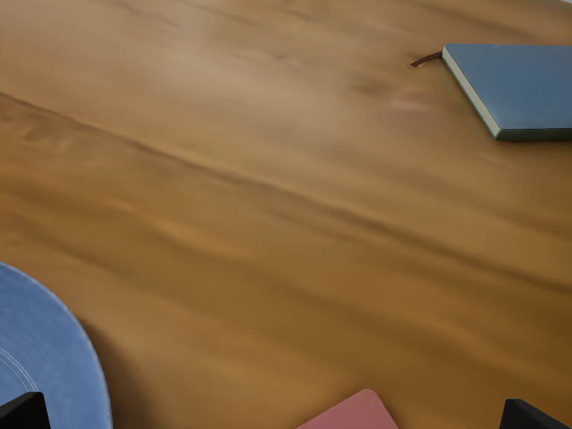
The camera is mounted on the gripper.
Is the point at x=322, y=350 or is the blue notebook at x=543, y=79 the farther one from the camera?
The blue notebook at x=543, y=79.
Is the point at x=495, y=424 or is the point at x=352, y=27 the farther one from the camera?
The point at x=352, y=27.
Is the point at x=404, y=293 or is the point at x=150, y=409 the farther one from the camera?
The point at x=404, y=293.
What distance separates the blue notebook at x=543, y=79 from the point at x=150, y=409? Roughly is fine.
Approximately 19 inches.
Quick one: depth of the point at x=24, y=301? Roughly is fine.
Approximately 10 inches.
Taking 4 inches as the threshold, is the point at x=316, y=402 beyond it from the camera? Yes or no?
Yes.
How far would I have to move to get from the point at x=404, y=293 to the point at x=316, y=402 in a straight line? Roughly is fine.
Approximately 4 inches.
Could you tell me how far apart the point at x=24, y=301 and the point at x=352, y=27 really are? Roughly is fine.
Approximately 18 inches.
